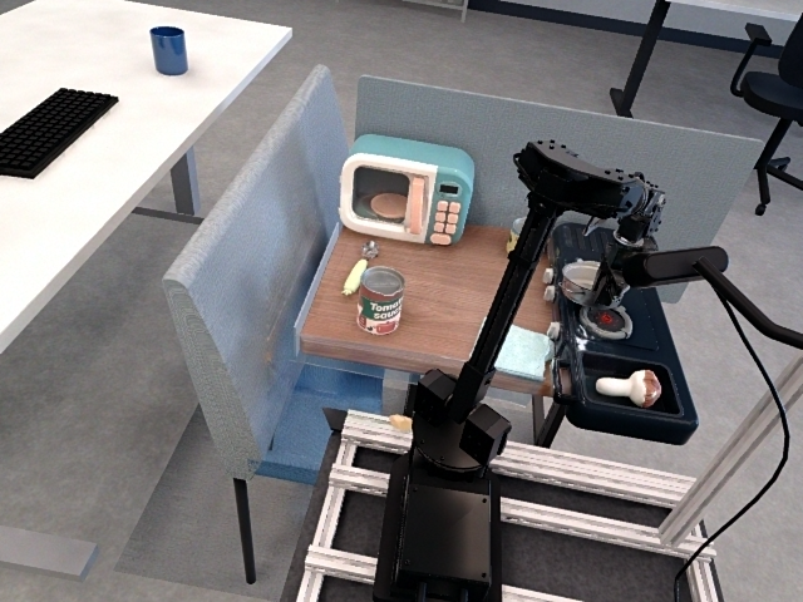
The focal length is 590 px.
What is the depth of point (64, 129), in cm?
116.8
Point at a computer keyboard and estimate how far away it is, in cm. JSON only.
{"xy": [31, 132], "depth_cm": 114.4}
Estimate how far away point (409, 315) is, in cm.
94.4
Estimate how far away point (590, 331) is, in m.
0.890
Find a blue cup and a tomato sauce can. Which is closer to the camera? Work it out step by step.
Blue cup: pixel (164, 62), depth ≈ 144.0 cm
Tomato sauce can: pixel (379, 305), depth ≈ 86.2 cm
Depths: 86.2 < 144.0
Closer: tomato sauce can
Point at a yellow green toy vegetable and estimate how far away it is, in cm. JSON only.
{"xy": [351, 286], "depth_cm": 96.0}
